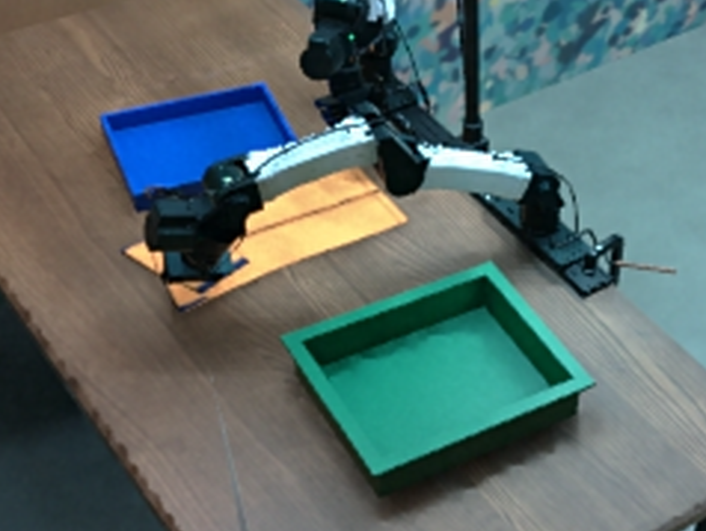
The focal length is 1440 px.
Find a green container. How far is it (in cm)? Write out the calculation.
Position in the image: (410, 390)
Edge pixels: (326, 419), (545, 326)
Size in pixels = √((545 − 326)² + (419 − 326)²) = 238 px
Real size ≈ 36.3 cm
Distance = focal length × real size ÷ size in pixels = 1440 × 36.3 ÷ 238 = 219.6 cm
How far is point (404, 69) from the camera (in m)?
3.623
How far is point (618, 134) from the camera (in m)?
3.893
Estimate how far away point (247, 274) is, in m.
2.281
